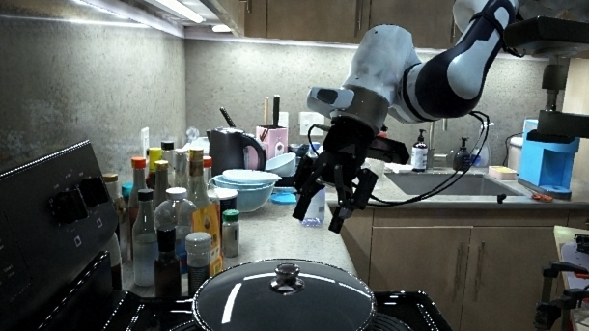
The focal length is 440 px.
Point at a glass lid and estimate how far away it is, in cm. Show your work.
Location: (314, 319)
Edge pixels: (192, 307), (376, 307)
Size in the image = 376 − 192 = 184 px
Physical size ≈ 26.4 cm
Depth = focal length × physical size ÷ size in the image = 440 × 26.4 ÷ 184 = 63.1 cm
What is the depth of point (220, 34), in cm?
202.7
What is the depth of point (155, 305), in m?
0.753
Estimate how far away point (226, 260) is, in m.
1.071
